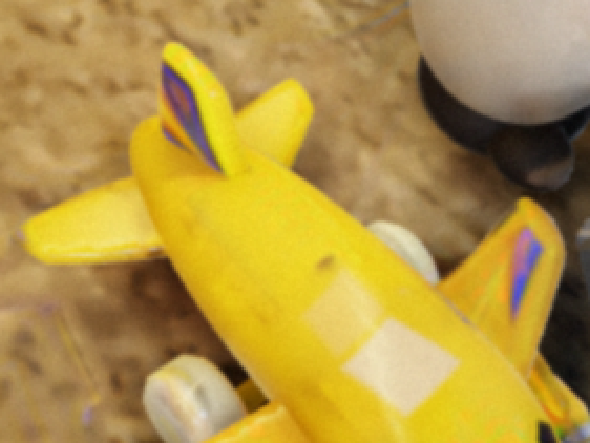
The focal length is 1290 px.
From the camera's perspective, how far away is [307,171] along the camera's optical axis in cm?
31.0

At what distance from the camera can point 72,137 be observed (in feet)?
1.010

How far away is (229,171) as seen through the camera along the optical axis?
10.07 inches

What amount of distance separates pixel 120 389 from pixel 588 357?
106mm

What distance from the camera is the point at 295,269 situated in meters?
0.243

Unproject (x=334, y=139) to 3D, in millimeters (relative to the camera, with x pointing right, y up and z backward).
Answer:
(10, 20, -314)

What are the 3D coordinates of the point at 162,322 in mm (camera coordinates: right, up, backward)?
(-29, -22, -288)

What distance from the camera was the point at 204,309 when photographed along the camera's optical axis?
0.258 metres

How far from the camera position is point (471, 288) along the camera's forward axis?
0.263 meters

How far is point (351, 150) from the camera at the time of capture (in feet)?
1.029

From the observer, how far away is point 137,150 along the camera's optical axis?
27.4 centimetres

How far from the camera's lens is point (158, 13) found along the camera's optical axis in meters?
0.327

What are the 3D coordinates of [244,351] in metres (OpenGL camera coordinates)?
(-0.009, -0.025, -0.248)
